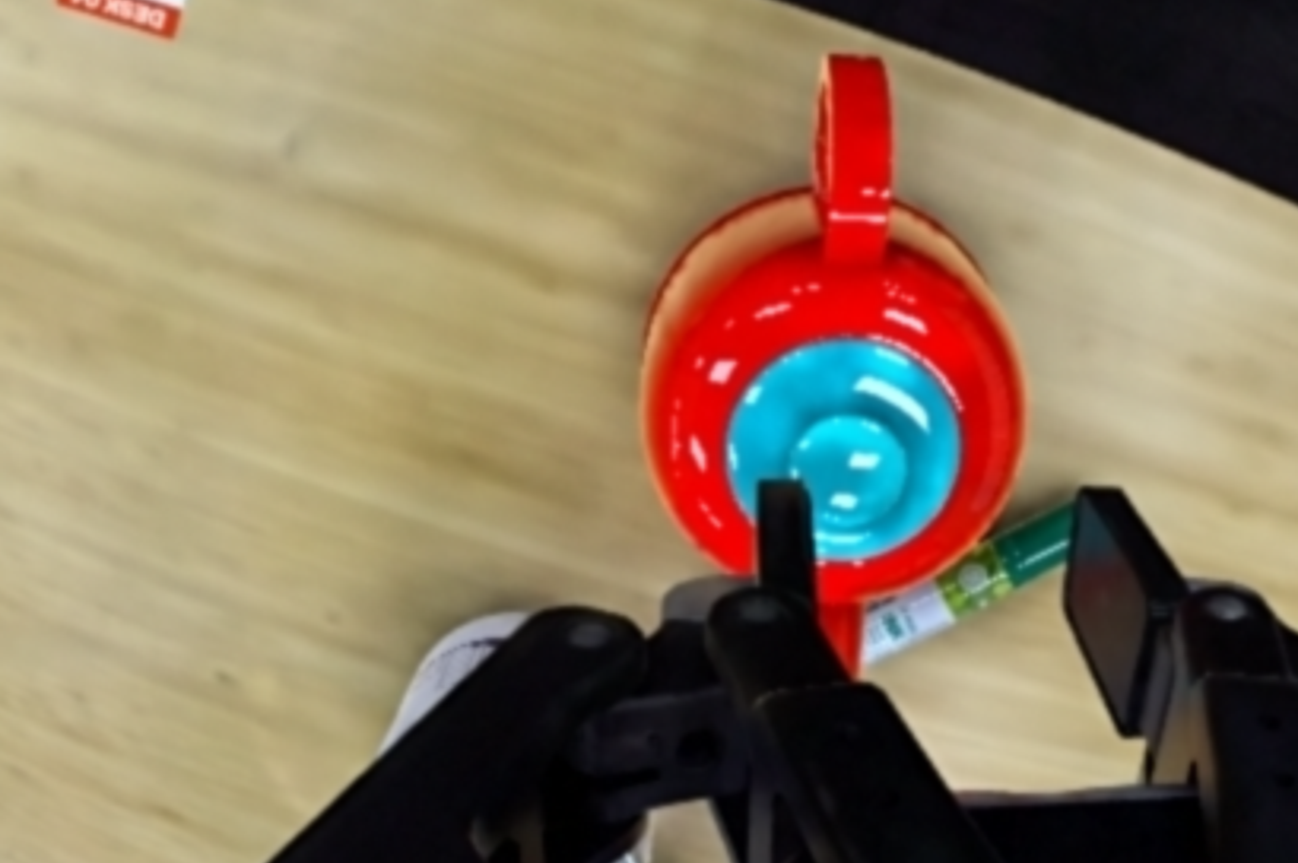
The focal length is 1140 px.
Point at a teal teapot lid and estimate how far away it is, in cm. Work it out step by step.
Pixel: (852, 410)
Edges: (727, 448), (957, 448)
Size in the image = 957 - 727 = 230 px
Physical size ≈ 5.5 cm
Depth = focal length * physical size / size in the image = 1140 * 5.5 / 230 = 27.3 cm
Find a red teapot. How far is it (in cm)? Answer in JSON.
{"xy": [823, 255], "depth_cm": 26.3}
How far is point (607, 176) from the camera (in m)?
0.335
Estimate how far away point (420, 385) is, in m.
0.354
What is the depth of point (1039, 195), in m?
0.337
